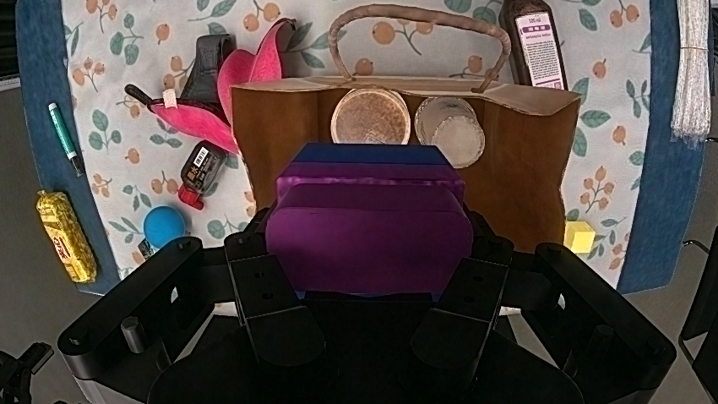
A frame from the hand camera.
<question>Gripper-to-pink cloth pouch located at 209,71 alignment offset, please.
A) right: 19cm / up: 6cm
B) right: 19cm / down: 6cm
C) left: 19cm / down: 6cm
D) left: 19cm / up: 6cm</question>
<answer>D</answer>
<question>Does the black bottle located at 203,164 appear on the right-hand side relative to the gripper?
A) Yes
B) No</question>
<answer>B</answer>
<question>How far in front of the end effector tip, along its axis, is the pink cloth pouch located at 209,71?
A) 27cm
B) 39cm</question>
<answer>A</answer>
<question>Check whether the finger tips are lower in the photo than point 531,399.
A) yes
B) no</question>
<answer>B</answer>
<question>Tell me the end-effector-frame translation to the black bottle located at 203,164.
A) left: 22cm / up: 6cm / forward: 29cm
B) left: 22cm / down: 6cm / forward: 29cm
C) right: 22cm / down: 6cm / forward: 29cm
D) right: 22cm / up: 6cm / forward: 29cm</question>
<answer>B</answer>
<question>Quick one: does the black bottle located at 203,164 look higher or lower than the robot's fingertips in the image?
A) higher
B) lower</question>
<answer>A</answer>
